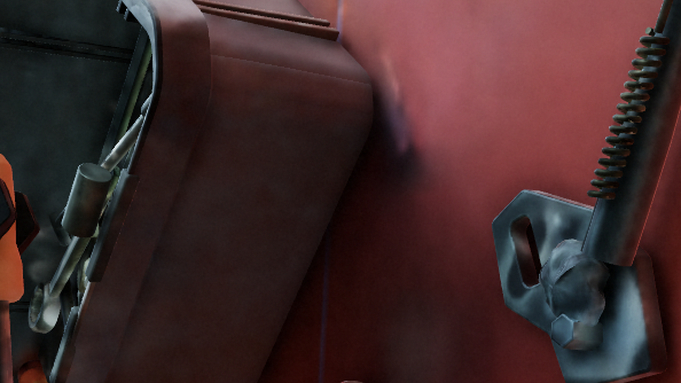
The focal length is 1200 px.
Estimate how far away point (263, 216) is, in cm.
51.8
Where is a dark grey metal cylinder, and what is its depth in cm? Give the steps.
Position in the image: (87, 174)
Edge pixels: (75, 236), (97, 165)
Span in pixels = √((97 − 75)² + (236 − 165)²) = 74 px
Physical span ≈ 3.0 cm
Depth = focal length × physical span ÷ span in pixels = 1200 × 3.0 ÷ 74 = 48.6 cm
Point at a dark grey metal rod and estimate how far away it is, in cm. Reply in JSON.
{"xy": [582, 274], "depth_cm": 37.9}
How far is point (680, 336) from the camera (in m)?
0.368
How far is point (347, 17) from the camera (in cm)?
53.6
